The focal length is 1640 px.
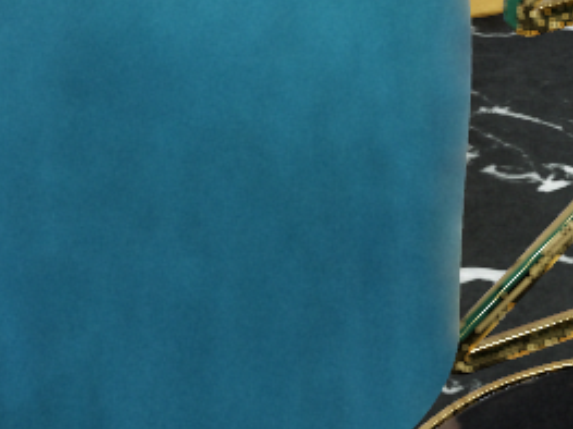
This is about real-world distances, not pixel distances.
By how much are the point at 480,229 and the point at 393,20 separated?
0.308m

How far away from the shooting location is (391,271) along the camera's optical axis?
191 mm

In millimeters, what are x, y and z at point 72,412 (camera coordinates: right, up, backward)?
(-25, -23, -188)

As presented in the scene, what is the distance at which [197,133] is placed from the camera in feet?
0.551

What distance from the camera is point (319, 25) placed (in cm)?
16.9

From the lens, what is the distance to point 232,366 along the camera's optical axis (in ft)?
0.607

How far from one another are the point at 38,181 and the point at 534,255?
10.2cm

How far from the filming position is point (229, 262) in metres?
0.177

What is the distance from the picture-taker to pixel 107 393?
0.608 feet

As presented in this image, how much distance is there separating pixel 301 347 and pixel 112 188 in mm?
32

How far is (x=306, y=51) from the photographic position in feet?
0.554

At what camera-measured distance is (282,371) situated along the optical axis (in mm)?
188

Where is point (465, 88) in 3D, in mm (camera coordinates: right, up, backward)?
(21, 15, -196)

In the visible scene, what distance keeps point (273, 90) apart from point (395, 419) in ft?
0.182

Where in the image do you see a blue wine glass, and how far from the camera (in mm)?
(245, 253), 177 mm
